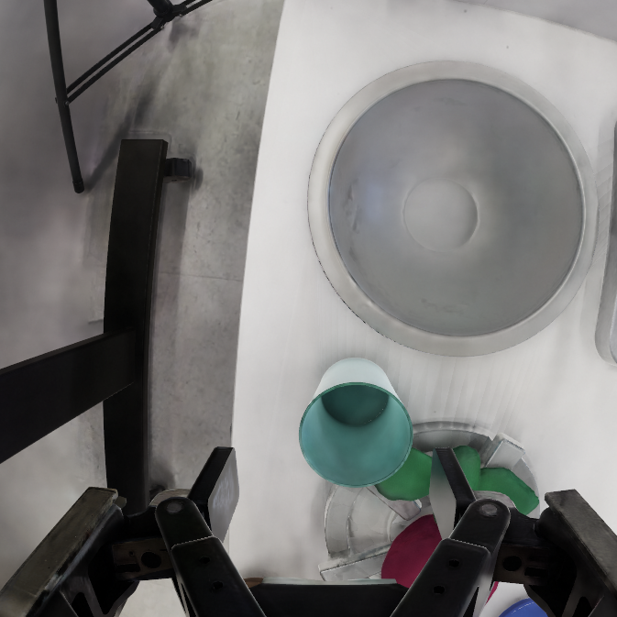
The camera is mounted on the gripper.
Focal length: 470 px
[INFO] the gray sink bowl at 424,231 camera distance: 30.0 cm.
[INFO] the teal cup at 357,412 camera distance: 25.2 cm.
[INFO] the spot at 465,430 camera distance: 23.9 cm.
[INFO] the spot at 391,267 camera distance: 29.0 cm.
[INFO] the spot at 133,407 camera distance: 65.2 cm.
